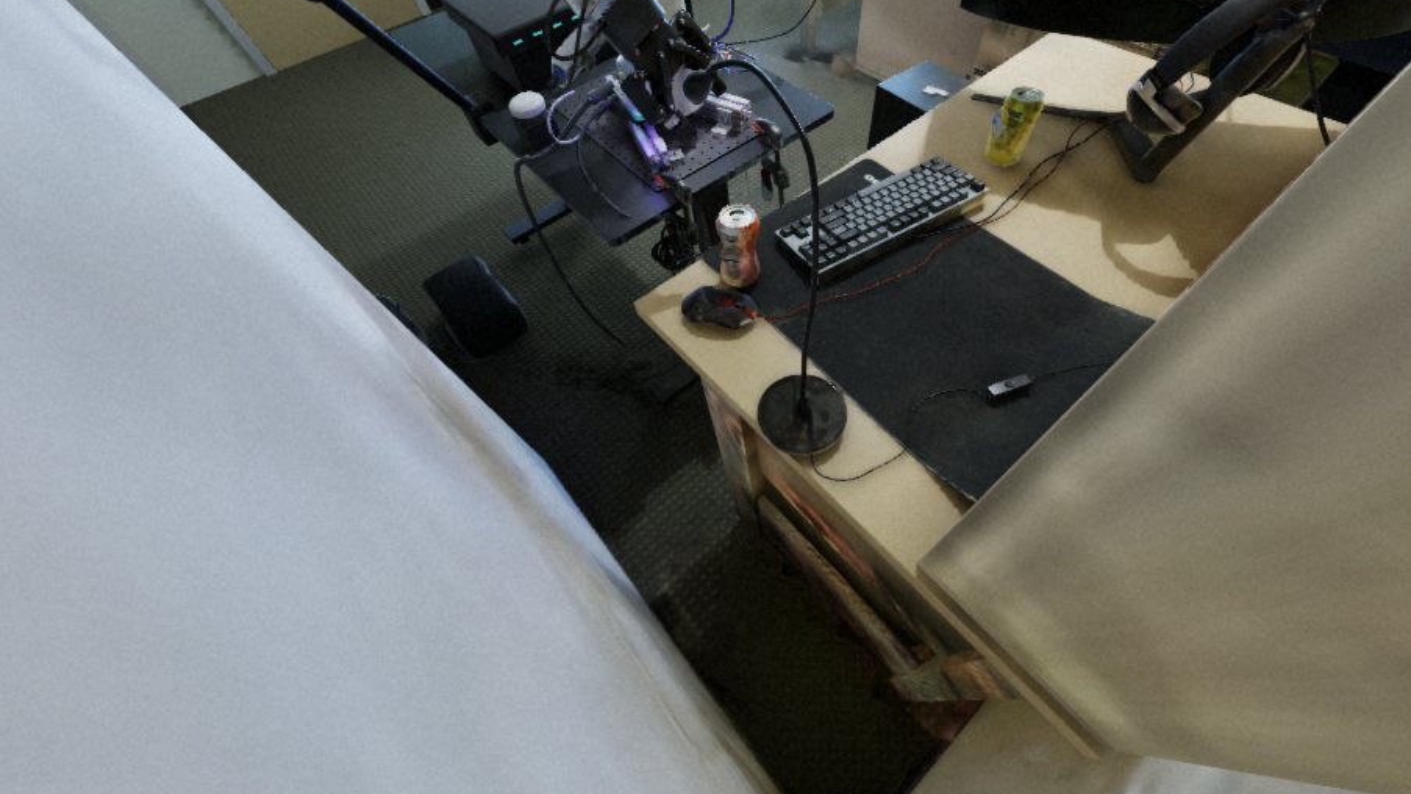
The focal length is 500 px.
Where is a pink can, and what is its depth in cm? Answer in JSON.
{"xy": [739, 247], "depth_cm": 73.9}
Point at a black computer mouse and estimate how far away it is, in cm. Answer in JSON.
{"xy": [696, 302], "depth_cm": 76.7}
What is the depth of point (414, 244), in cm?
209.9
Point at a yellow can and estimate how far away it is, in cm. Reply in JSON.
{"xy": [999, 147], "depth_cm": 90.0}
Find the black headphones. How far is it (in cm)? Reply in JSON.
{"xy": [1160, 92], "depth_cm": 70.9}
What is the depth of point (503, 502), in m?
0.687
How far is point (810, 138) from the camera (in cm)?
230.2
